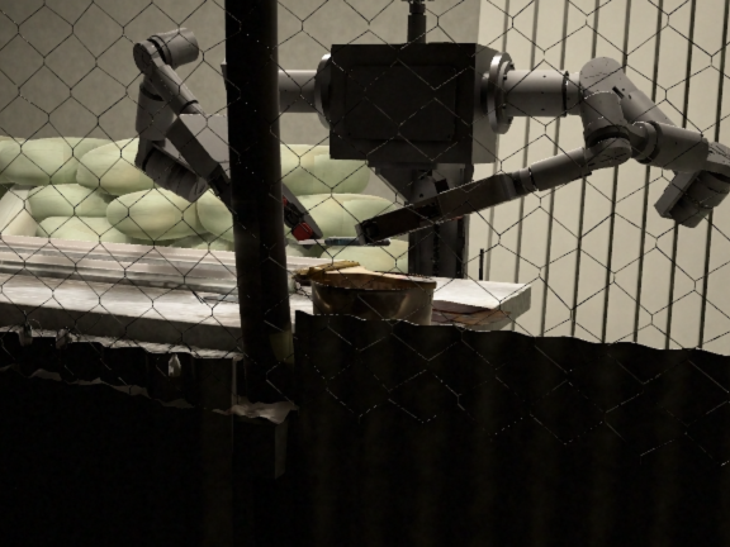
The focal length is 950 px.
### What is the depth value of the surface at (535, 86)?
I'd estimate 6.2 ft.

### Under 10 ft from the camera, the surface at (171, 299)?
yes

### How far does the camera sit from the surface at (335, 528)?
Looks like 4.5 ft.

